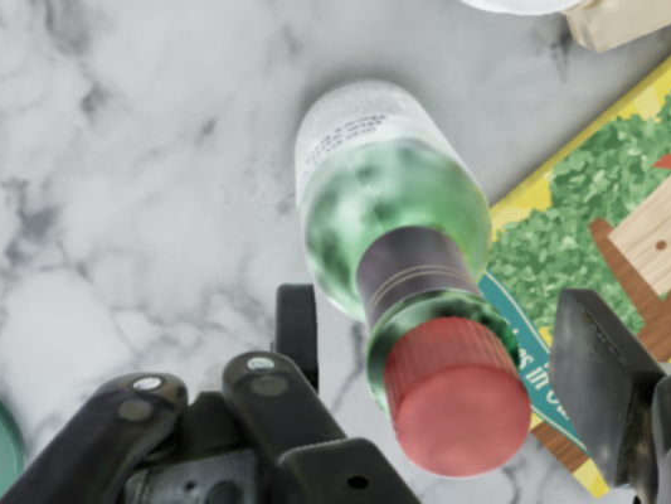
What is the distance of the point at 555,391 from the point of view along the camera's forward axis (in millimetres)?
169

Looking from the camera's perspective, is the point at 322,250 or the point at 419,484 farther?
the point at 419,484

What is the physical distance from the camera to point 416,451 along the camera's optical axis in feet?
0.455

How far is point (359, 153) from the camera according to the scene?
8.16 inches

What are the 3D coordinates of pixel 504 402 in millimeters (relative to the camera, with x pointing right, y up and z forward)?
(27, -24, 136)

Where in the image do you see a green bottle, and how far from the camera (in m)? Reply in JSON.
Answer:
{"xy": [390, 233], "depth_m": 0.187}

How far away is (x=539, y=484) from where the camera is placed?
14.23 inches

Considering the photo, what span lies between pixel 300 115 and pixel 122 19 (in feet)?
0.222

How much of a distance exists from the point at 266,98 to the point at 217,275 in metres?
0.070

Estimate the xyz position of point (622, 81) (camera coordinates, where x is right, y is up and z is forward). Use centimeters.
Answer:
(10.1, 6.0, 29.9)

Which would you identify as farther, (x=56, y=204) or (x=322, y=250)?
(x=56, y=204)

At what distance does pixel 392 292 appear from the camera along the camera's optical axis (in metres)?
0.164

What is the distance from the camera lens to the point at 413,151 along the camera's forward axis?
0.203m

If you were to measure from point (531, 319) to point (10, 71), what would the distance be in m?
0.208

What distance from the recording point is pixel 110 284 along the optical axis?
1.035ft

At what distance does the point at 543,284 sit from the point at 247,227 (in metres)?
0.112

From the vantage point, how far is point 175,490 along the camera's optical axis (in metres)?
0.115

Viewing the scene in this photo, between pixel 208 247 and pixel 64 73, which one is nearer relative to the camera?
pixel 64 73
